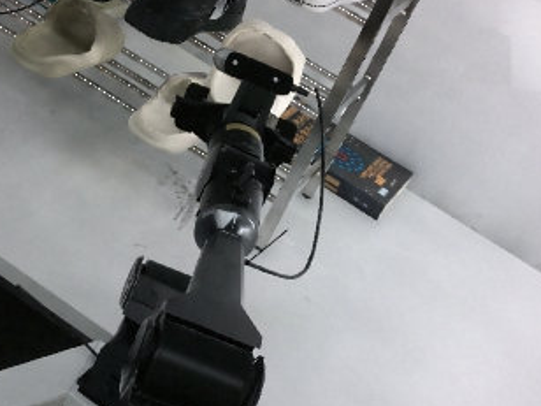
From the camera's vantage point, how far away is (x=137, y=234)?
1313mm

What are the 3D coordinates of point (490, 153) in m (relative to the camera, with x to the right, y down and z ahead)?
(0.380, -0.084, 1.715)

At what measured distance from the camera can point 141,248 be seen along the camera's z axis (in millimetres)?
1291

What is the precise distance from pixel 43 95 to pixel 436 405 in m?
0.75

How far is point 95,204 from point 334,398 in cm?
41.6

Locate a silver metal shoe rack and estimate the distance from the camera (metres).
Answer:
(353,102), 1.510 metres

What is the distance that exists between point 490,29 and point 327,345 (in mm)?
655

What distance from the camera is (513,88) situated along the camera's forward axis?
1664 mm

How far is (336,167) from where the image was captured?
1.66 metres

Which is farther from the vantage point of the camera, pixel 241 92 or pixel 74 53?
pixel 74 53

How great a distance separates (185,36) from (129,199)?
0.24 m

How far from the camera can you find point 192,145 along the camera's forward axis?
4.628 ft

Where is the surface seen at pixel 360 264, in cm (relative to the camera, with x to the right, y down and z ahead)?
(13.8, 9.5, 150.5)

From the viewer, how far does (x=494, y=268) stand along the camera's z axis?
1688 millimetres

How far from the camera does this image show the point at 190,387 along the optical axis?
703 mm

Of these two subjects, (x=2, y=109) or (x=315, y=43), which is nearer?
(x=2, y=109)

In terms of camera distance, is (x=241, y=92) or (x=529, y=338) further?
(x=529, y=338)

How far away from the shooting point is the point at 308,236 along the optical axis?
4.937 ft
